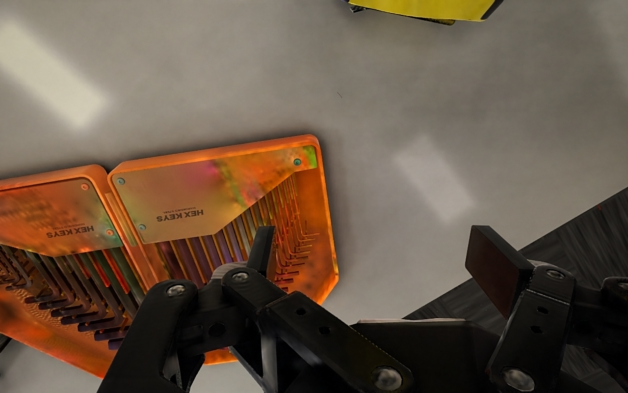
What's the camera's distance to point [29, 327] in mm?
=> 290
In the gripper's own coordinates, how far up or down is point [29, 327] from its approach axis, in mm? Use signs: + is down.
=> 125
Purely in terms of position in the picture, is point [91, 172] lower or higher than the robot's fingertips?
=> higher
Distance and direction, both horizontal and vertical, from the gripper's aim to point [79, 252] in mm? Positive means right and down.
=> [-184, 44]
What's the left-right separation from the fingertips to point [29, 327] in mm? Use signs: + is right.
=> -255
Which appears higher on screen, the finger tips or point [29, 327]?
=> the finger tips
